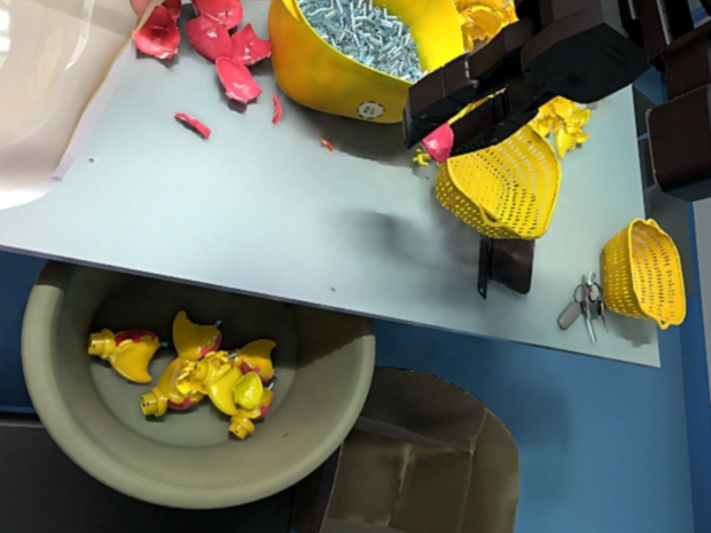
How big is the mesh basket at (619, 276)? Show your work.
True size ≈ 16.9 cm
Edges: (638, 217), (646, 319)
Size in pixels = √((646 - 638)² + (319 - 217)²) = 102 px
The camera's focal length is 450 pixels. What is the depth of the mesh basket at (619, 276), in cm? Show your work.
Distance = focal length · true size / size in pixels = 450 · 16.9 / 102 = 74.6 cm
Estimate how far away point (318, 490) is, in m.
0.899
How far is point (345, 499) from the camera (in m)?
1.223
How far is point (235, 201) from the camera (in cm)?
43.1
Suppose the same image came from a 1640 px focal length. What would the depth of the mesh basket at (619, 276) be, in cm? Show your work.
Distance = focal length · true size / size in pixels = 1640 · 16.9 / 102 = 271.7 cm
